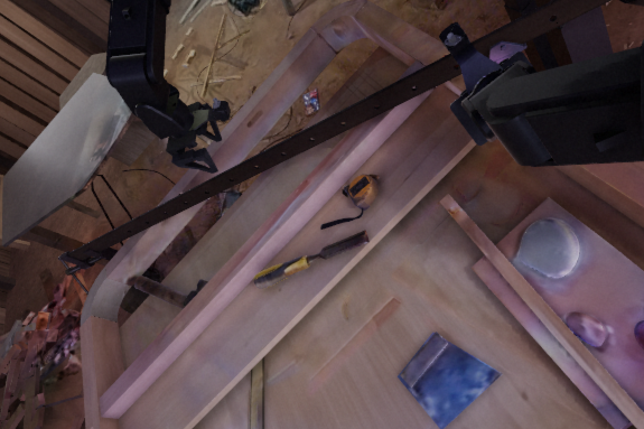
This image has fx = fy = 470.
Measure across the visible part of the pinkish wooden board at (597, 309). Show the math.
Real size ~ 11.1 cm
Endpoints: (572, 332), (642, 270)
Size in the image = sqrt((642 - 572)**2 + (332 - 270)**2) = 94 px
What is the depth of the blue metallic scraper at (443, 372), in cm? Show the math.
Real size ~ 10.7 cm
Endpoints: (420, 347), (471, 402)
Size in the image = sqrt((471 - 420)**2 + (402 - 347)**2) = 75 px
Distance from the camera = focal length * real size / size in the image = 470 * 10.7 / 75 = 67.1 cm
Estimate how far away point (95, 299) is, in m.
1.259
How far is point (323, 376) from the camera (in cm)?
80.3
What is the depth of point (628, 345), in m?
0.537
